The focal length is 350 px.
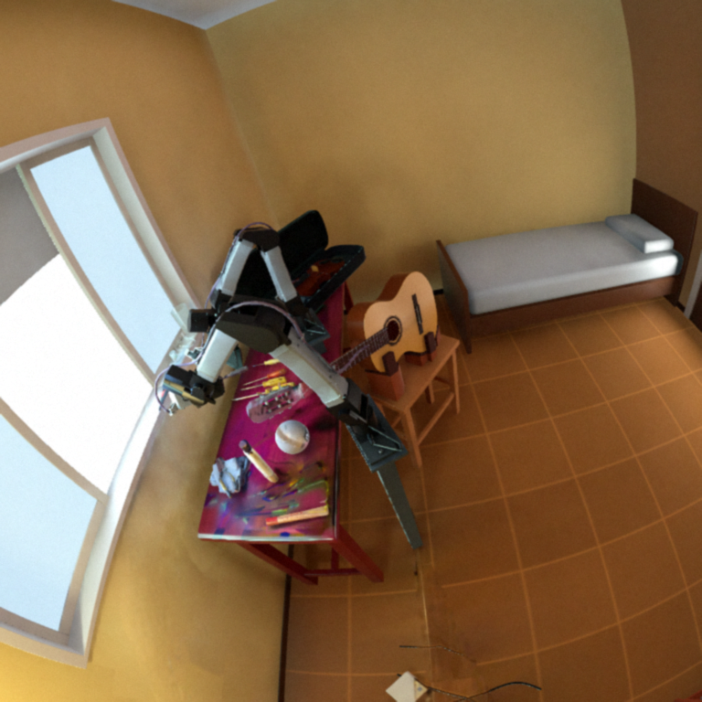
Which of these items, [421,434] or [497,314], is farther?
[497,314]

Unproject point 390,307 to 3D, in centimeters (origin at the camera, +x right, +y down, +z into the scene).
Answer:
(15.8, -17.2, 137.2)

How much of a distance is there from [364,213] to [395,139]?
615 mm

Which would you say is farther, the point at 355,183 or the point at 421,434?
the point at 355,183

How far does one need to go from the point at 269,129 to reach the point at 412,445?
87.80 inches

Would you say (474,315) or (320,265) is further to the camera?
(474,315)

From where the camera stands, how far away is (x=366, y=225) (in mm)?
2559

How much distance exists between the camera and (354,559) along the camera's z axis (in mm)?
1095

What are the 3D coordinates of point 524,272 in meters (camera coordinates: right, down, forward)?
(1.133, -0.511, 2.056)

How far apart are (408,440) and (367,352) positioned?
585 millimetres

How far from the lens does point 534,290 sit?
1.991 meters

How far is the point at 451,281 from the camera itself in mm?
2362

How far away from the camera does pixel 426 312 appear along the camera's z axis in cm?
154.7

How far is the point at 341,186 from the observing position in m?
2.354

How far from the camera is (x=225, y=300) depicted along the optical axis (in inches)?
40.73

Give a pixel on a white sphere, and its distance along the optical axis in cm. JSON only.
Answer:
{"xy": [287, 441], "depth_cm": 98.4}

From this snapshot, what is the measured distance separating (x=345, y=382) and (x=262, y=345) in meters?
0.217

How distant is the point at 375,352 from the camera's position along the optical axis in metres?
1.333
